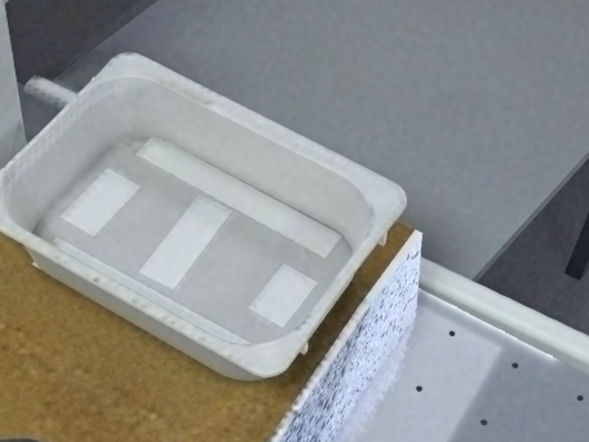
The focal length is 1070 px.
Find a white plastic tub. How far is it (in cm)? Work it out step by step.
Pixel: (274, 248)
Opposite edges: (123, 317), (244, 107)
Apparent size = √((244 − 123)² + (317 − 107)²) = 242 px
Actual size ≈ 28.9 cm
Distance = focal length × actual size / apparent size = 1070 × 28.9 / 242 = 127.8 cm
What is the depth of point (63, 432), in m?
1.156
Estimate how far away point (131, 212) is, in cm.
130.7
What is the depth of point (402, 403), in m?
1.401
